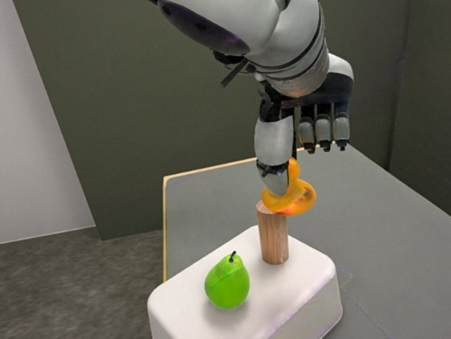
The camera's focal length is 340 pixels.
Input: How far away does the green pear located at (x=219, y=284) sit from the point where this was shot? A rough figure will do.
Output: 17 inches
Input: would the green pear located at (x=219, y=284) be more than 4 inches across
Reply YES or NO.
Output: NO
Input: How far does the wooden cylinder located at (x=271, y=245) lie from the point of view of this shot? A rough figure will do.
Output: 20 inches
